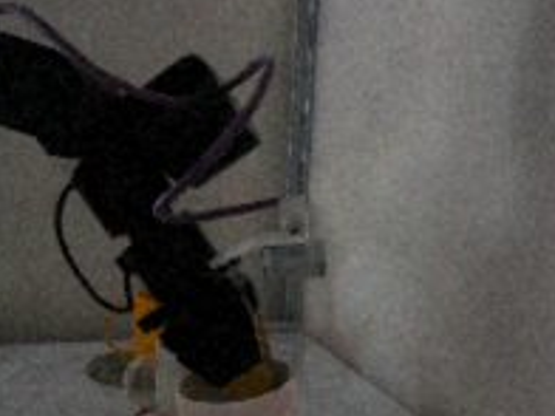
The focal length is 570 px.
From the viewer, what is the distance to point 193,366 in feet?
1.243

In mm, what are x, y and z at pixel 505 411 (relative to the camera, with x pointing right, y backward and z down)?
(213, -509, 192)

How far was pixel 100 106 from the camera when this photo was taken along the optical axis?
0.409 meters

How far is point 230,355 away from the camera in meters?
0.377

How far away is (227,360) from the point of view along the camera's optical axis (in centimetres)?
37.8

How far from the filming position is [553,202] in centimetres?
47.9

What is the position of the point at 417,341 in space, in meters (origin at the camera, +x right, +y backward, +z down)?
(0.165, -0.655, 0.160)

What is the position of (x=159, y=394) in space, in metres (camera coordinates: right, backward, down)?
(-0.119, -0.561, 0.193)

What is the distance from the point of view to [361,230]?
0.808 m

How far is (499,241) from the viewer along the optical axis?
0.537 meters

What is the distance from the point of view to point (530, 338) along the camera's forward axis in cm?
48.8

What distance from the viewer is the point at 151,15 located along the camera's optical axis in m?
0.947
